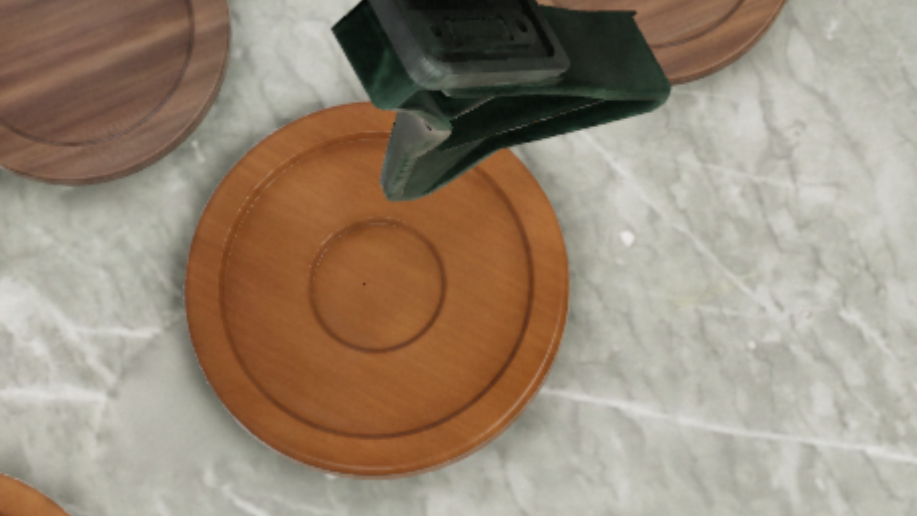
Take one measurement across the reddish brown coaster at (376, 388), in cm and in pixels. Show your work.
Physical span ≈ 11.1 cm
Edge pixels: (193, 233), (555, 360)
Apparent span = √((555 - 193)² + (360 - 233)²) = 384 px
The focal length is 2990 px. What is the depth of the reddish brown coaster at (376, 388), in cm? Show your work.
Depth = focal length · physical span / apparent span = 2990 · 11.1 / 384 = 86.4 cm
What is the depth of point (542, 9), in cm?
65.0
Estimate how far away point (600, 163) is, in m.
0.881
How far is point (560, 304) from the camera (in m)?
0.858
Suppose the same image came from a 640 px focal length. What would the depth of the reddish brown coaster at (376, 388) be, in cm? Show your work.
Depth = focal length · physical span / apparent span = 640 · 11.1 / 384 = 18.5 cm
